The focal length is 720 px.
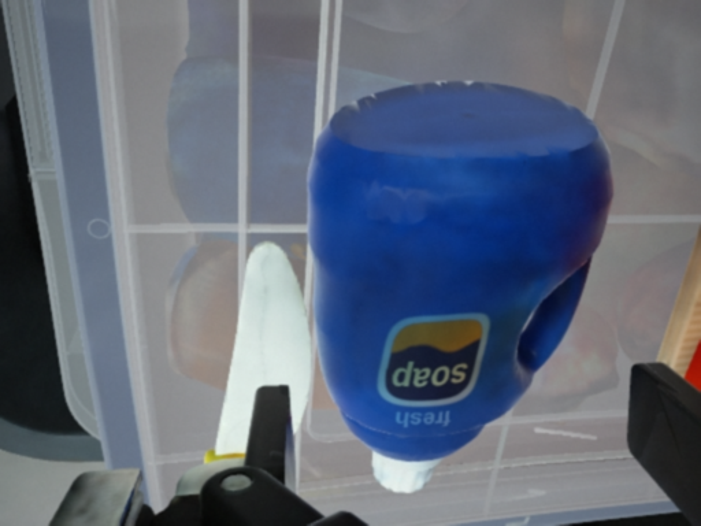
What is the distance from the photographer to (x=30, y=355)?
0.344 metres

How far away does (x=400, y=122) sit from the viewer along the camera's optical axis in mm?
156

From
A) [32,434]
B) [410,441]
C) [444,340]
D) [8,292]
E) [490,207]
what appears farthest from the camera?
[8,292]

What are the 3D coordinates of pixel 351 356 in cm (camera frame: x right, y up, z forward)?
(0.0, -2.3, 17.5)

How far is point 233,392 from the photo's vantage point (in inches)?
8.53

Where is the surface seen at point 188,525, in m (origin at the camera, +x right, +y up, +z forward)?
(-0.025, -0.041, 0.113)

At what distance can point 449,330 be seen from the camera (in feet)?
0.546

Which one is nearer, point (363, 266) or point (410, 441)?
point (363, 266)

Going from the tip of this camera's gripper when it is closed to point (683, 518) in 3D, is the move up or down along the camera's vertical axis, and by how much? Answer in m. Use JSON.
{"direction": "down", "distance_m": 0.109}

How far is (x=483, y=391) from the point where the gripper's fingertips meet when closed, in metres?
0.017

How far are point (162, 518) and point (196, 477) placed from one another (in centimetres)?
1.1

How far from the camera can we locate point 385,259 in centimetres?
15.2

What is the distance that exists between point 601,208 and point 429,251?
0.134 ft

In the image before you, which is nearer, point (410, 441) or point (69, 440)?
point (410, 441)

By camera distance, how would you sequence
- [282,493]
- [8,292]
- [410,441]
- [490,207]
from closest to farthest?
1. [282,493]
2. [490,207]
3. [410,441]
4. [8,292]

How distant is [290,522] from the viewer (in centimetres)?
10.2

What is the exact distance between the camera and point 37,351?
1.145 ft

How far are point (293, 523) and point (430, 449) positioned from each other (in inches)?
3.89

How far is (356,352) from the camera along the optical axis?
0.569ft

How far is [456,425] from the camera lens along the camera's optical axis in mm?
190

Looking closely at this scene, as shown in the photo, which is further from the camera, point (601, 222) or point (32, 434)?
point (32, 434)

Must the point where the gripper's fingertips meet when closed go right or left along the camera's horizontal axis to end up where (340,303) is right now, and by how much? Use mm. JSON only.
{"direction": "left", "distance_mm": 27}

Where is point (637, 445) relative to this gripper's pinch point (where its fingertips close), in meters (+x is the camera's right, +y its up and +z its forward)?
(0.039, -0.008, -0.012)

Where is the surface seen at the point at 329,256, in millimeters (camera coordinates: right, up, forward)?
(-5, 1, 159)

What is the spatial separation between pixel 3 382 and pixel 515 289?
25.3 cm

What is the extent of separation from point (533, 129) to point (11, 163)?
29.2 centimetres

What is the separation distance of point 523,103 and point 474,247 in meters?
0.042
